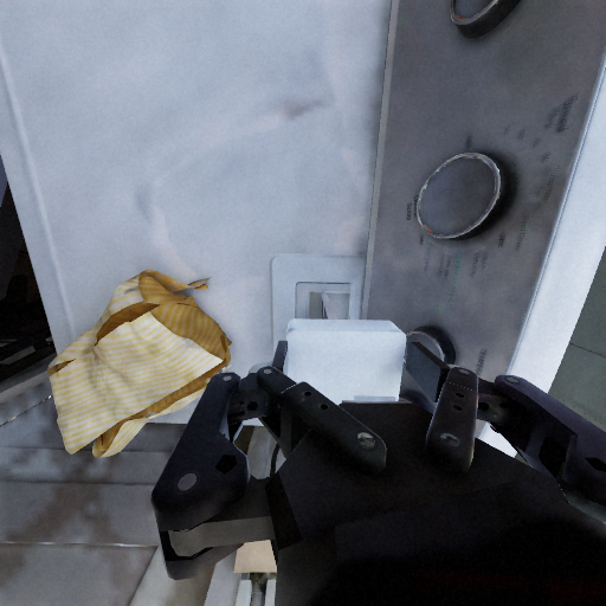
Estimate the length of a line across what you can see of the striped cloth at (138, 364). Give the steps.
Physical size ≈ 17.1 cm
Edge pixels: (103, 313), (171, 411)
Apparent size = √((171 − 103)² + (411 − 313)²) = 119 px
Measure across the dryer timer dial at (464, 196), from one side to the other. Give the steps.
Physical size ≈ 7.0 cm
Edge pixels: (436, 168), (493, 224)
Apparent size = √((493 − 436)² + (224 − 168)²) = 80 px
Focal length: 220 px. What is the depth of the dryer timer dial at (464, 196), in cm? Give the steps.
Depth = focal length × physical size / apparent size = 220 × 7.0 / 80 = 19.2 cm
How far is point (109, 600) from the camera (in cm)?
33.9
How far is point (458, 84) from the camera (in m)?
0.198
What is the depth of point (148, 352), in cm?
27.2
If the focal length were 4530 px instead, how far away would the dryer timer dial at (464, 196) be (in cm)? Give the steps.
Depth = focal length × physical size / apparent size = 4530 × 7.0 / 80 = 396.4 cm
